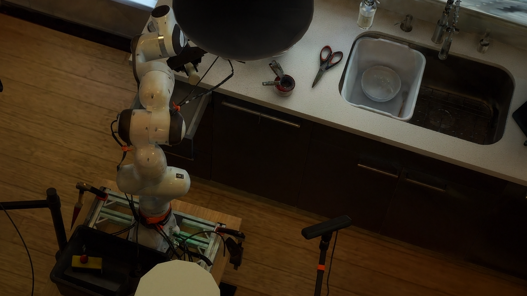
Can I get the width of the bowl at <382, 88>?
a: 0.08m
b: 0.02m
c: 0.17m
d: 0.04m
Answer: c: 0.17m
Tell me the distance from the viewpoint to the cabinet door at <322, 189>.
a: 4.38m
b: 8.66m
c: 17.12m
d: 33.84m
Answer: a: 4.38m
